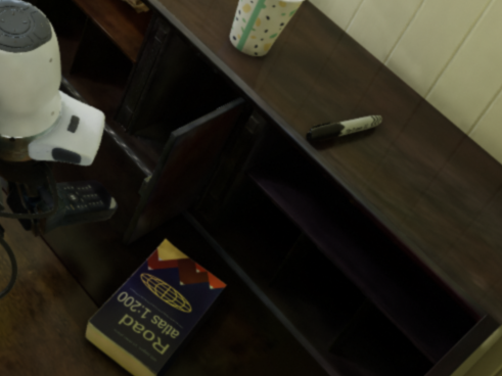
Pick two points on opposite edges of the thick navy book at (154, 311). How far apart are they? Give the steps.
Real span ≈ 11.4 cm
Endpoints: (121, 286), (191, 339)
Apparent span = sqrt((191 - 121)^2 + (339 - 286)^2) = 88 px
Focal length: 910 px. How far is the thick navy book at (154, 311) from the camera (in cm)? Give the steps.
Depth = focal length * real span / apparent span = 910 * 11.4 / 88 = 117.9 cm
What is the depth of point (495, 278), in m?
1.110
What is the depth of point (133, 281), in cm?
121.6
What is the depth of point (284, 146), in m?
1.335
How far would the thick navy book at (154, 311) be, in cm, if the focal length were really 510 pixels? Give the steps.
Depth = focal length * real span / apparent span = 510 * 11.4 / 88 = 66.1 cm
